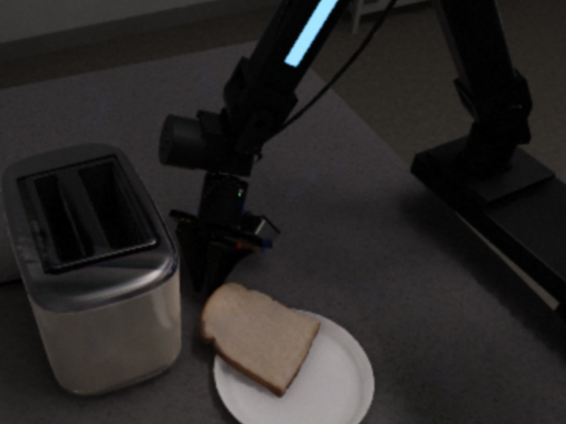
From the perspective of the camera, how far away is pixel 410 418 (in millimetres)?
692

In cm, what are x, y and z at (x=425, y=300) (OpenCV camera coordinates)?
(18.8, 12.2, 83.1)

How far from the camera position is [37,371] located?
67.0cm

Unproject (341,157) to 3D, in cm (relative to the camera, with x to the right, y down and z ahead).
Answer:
(9.4, -9.0, 105.3)

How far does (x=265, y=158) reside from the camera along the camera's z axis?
1.03 meters

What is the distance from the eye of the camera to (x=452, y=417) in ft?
2.30

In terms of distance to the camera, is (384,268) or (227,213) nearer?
(227,213)

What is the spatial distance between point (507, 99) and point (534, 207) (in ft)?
0.56

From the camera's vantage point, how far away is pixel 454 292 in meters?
0.85

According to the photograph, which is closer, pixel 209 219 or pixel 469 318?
pixel 209 219

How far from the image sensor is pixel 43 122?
1049 millimetres

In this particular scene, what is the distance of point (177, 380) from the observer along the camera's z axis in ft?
2.25

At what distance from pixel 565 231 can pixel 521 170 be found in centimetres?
10.2

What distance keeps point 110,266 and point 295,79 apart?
0.935 feet

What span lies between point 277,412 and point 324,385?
7.0 cm

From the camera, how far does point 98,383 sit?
2.072 feet
